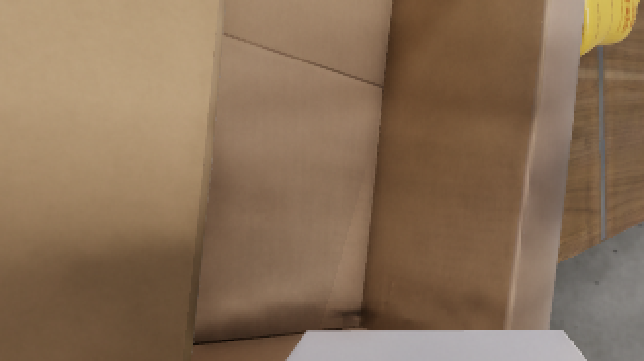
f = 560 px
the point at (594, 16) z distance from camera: 0.535 meters.
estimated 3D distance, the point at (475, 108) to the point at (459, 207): 0.066 meters.
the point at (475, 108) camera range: 0.361 meters.
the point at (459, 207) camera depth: 0.360 meters.
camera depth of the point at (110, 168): 0.177 meters.
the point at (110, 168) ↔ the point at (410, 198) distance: 0.250 meters.
